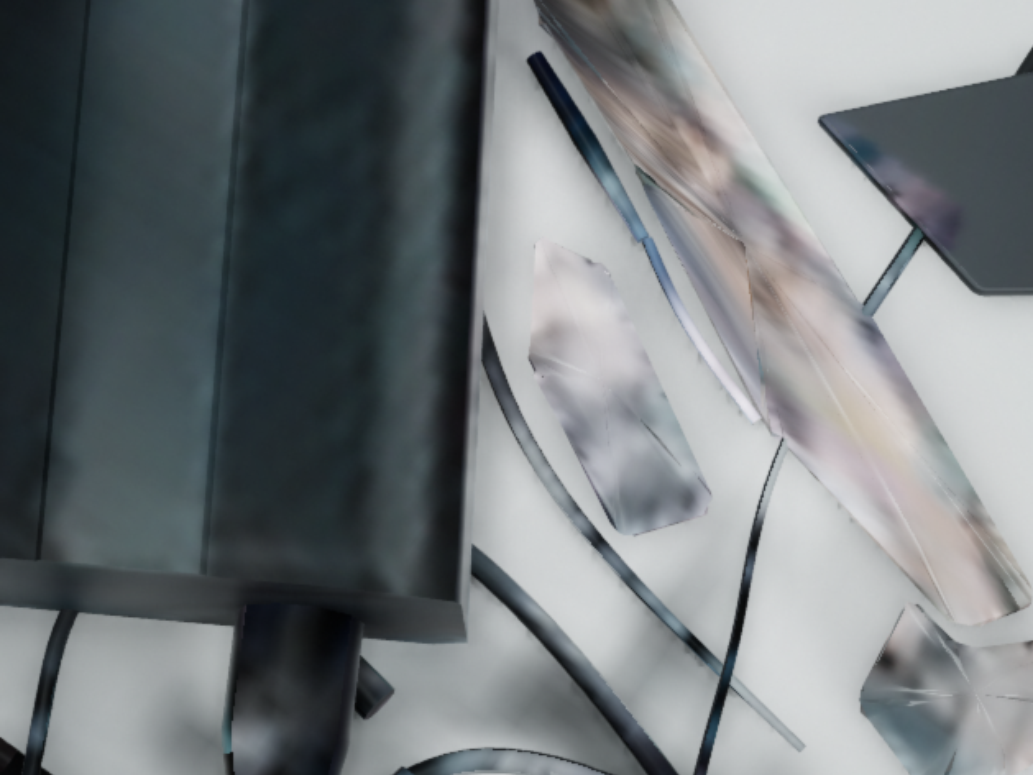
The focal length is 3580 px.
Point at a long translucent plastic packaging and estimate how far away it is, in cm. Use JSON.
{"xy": [662, 81], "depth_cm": 77.8}
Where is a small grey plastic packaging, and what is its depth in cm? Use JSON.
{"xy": [572, 347], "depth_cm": 76.3}
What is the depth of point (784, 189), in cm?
77.2
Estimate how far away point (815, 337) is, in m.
0.762
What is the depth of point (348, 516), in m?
0.704
